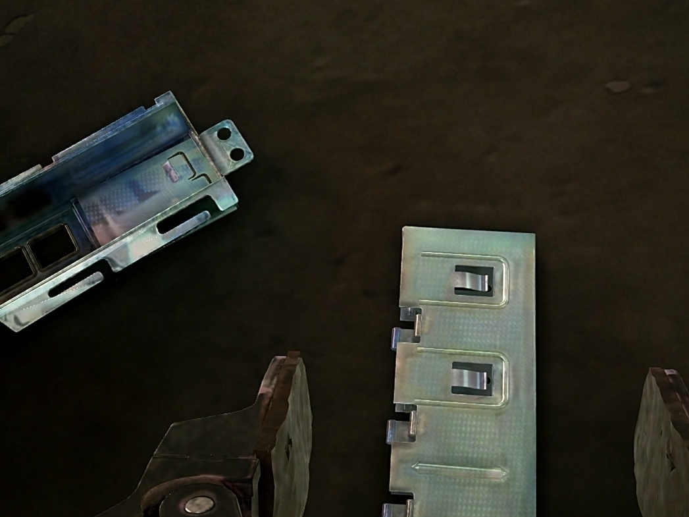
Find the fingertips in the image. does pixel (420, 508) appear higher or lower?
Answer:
Lower.
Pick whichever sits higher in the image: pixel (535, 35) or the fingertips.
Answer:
Pixel (535, 35).
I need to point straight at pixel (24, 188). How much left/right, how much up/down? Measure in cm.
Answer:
Left by 10.3 cm and up by 2.2 cm.
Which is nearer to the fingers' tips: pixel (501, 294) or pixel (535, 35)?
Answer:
Pixel (501, 294).
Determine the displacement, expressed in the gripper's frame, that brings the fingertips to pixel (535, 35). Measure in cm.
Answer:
Right by 2.0 cm, up by 5.2 cm and forward by 11.0 cm.
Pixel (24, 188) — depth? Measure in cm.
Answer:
21.5 cm.
